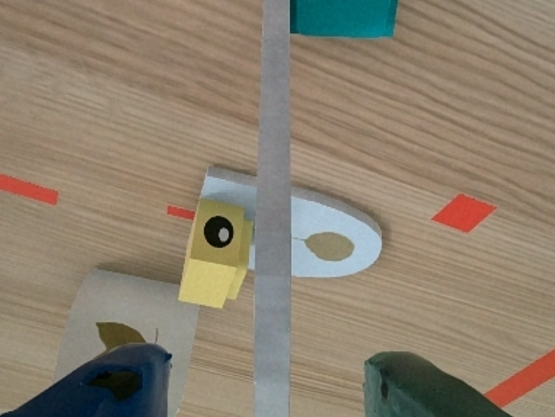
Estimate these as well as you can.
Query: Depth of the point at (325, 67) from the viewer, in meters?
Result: 0.250 metres
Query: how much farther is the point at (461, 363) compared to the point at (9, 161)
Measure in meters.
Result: 0.103 metres
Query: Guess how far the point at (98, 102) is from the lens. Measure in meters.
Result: 0.270 metres
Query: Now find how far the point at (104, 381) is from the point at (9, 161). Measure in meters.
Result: 0.227 metres
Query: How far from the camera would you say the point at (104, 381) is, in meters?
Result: 0.095 metres
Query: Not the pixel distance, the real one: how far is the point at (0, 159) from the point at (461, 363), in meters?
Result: 0.266 metres
